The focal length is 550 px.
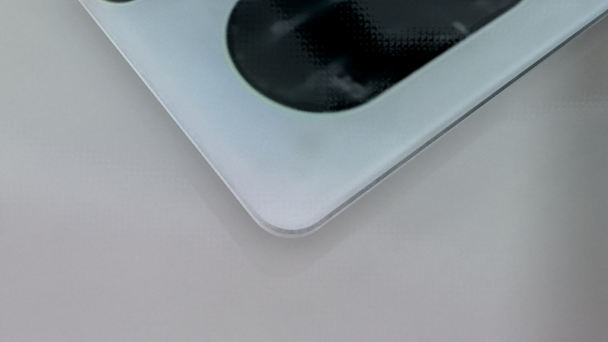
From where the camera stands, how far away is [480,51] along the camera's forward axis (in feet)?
0.481

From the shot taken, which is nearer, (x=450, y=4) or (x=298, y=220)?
(x=298, y=220)

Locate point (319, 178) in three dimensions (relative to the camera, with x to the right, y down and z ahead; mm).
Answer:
(4, 2, 125)

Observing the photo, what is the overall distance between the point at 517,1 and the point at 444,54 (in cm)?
3.1

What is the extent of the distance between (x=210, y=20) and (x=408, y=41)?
0.052 m

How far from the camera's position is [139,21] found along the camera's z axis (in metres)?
0.140

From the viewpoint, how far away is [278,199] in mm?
122

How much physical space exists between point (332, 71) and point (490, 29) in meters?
0.047

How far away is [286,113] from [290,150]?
0.033ft

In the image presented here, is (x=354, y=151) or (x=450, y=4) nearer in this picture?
(x=354, y=151)

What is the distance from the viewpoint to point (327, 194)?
0.124 metres

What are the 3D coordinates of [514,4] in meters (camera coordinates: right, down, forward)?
(0.059, -0.047, 0.155)

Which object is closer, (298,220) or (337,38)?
(298,220)

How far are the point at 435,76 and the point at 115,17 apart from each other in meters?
0.083

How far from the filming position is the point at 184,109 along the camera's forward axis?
0.426 feet

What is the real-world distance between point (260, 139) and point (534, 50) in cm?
7.9

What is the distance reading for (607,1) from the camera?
16.0cm

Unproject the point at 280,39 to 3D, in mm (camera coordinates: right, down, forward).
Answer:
(-6, -34, 142)

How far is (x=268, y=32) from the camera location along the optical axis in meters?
0.142

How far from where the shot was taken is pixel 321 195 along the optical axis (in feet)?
0.405

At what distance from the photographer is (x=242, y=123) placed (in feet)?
0.425
